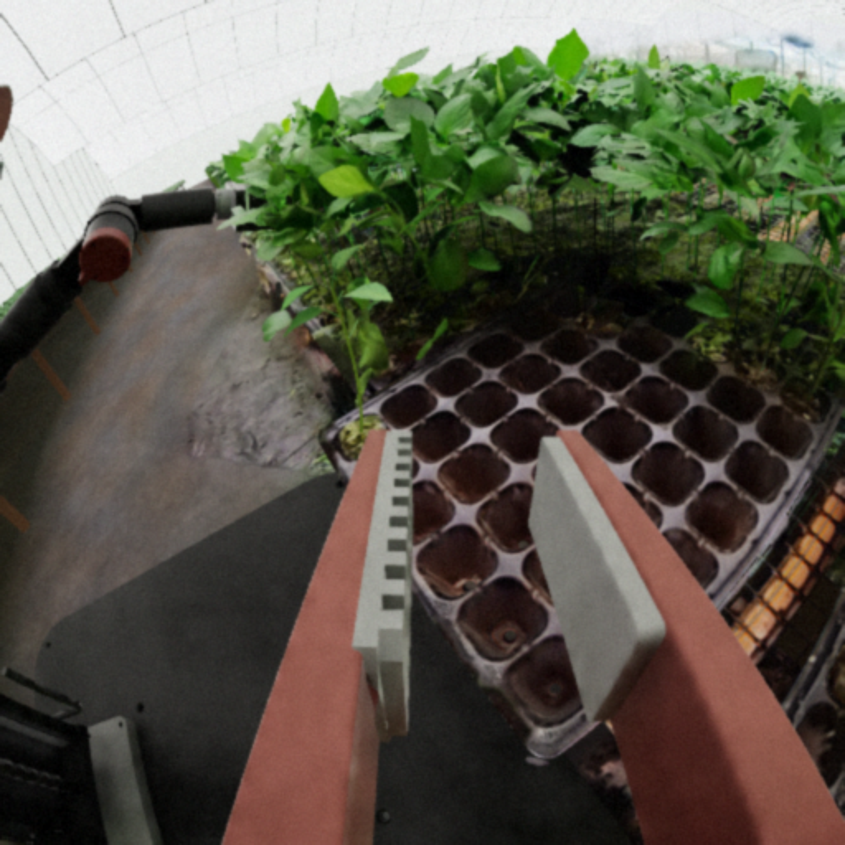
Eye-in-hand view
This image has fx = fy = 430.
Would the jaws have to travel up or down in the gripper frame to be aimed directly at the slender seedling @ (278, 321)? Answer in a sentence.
In the gripper frame, the vertical direction toward the slender seedling @ (278, 321) is down.
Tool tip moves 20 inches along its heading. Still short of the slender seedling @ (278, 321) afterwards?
Nope.
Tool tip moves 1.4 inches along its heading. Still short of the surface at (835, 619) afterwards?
Nope.
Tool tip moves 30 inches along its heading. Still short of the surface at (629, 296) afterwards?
Nope.
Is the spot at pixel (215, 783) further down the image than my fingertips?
Yep.
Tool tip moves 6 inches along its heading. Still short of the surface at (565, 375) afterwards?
Yep.
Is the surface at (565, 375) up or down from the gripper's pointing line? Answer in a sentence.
In the gripper's frame, the vertical direction toward the surface at (565, 375) is down.
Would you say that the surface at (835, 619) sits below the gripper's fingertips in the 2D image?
Yep.
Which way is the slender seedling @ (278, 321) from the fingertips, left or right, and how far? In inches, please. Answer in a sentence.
The arm's lateral step to align the jaws with the slender seedling @ (278, 321) is 4.2 inches to the left.
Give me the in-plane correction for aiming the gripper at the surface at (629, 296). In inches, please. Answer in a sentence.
The planar move that aligns the end effector with the surface at (629, 296) is 6.7 inches to the right and 0.0 inches up.
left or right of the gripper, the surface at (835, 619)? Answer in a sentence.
The surface at (835, 619) is positioned to the gripper's right.
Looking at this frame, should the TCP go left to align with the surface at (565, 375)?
Nope.
